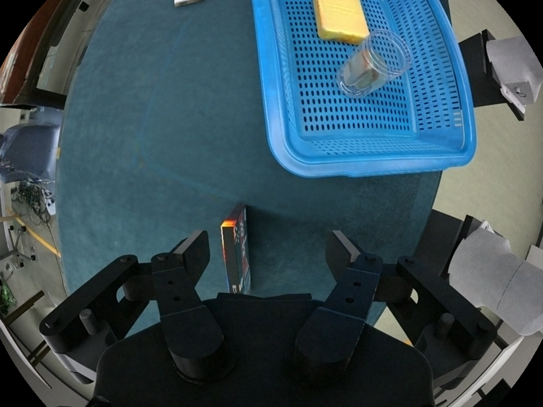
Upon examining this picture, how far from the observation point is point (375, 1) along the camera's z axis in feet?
0.678

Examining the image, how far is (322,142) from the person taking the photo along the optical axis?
0.797ft

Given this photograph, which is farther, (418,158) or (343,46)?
(343,46)

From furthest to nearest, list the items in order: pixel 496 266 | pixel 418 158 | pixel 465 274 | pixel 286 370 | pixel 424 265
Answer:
pixel 465 274, pixel 496 266, pixel 418 158, pixel 424 265, pixel 286 370

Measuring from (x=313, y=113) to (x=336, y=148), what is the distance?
0.259 ft

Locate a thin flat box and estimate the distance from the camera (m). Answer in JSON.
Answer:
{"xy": [231, 238], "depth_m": 0.190}

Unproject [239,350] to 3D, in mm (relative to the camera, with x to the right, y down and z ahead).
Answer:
(-7, 34, 40)

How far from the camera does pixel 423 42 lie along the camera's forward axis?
0.179 meters

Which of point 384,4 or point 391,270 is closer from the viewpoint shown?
point 391,270

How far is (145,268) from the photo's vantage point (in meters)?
0.080

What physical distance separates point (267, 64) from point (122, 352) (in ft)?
0.652

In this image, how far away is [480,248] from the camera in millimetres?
245

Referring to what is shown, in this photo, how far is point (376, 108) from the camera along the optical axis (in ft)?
0.825

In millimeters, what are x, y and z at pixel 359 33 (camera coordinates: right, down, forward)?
(120, -234, 201)

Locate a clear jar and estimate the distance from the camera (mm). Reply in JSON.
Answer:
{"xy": [382, 51], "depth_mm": 174}

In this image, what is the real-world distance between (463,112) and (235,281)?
0.342 metres

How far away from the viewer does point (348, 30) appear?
0.201 metres

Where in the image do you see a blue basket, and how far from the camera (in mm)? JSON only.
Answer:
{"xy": [396, 159], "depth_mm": 172}

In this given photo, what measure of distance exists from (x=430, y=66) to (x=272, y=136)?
264 millimetres

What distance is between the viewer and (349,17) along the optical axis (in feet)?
0.641
